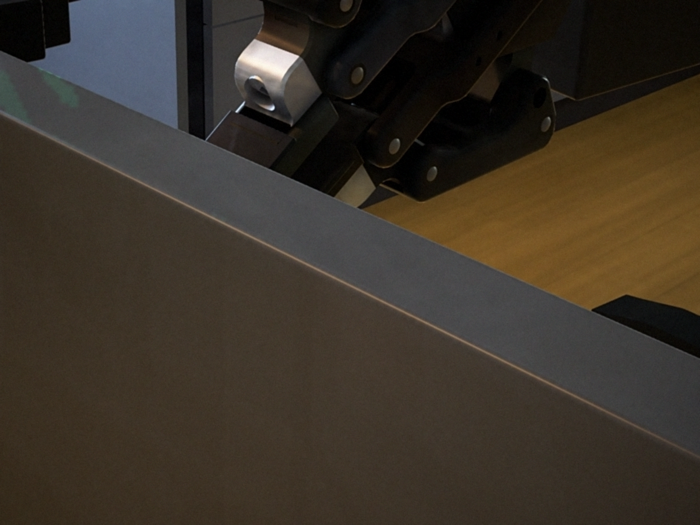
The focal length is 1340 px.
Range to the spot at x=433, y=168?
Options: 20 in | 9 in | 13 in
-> 13 in
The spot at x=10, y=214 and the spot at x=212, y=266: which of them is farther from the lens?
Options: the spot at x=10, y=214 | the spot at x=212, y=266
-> the spot at x=10, y=214
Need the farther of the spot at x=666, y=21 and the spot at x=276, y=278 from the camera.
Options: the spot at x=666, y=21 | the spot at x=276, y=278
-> the spot at x=666, y=21
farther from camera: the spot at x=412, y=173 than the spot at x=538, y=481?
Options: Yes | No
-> Yes
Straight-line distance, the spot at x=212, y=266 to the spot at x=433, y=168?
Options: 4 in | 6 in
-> 4 in
